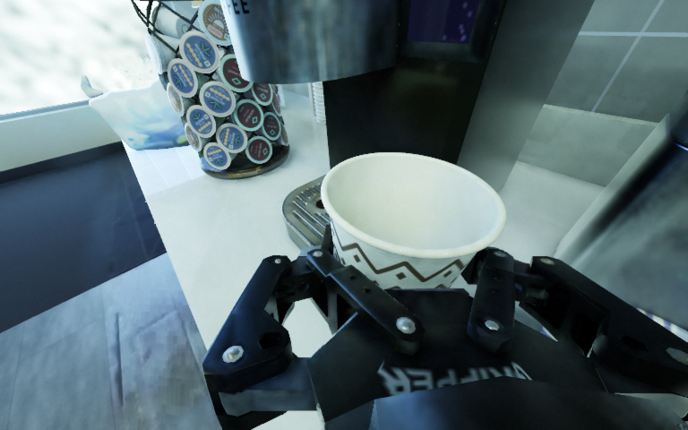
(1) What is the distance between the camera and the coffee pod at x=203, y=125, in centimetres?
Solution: 39.0 cm.
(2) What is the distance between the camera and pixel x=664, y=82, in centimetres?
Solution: 32.1 cm.
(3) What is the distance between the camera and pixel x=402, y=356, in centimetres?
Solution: 6.7 cm.
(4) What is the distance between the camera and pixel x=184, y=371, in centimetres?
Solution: 98.4 cm.
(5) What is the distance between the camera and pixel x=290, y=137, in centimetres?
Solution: 61.8 cm.
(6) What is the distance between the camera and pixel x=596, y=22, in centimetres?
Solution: 34.0 cm.
